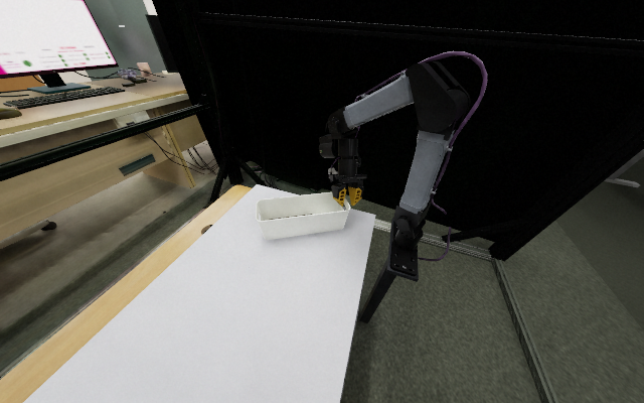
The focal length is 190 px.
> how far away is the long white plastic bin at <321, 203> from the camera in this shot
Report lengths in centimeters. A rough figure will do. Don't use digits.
Sixty-five centimetres.
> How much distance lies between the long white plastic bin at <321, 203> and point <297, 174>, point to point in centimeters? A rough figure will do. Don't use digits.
One hundred twelve centimetres.
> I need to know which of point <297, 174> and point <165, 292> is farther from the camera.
Point <297, 174>.
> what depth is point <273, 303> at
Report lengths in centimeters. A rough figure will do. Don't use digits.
Forty-six centimetres.
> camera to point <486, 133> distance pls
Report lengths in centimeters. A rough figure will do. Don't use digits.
One hundred four centimetres.
